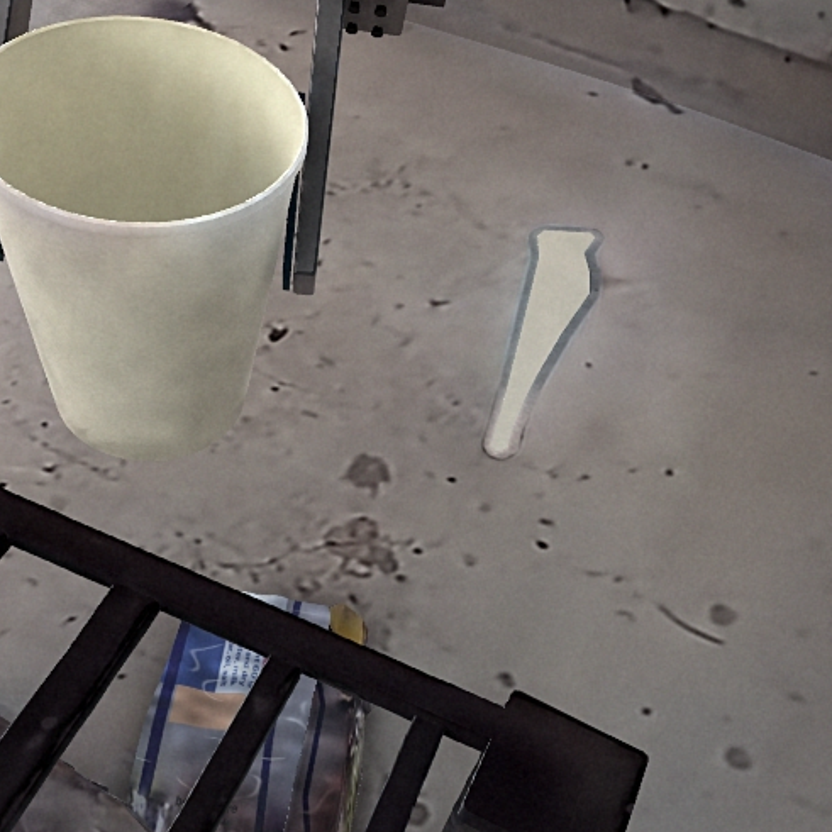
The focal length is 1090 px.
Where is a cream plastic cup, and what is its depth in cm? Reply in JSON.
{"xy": [104, 175], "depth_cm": 32.4}
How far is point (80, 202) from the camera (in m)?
0.33
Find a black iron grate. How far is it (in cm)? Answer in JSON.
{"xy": [548, 768], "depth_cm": 27.8}
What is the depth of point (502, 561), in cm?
50.3
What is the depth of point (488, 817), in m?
0.27
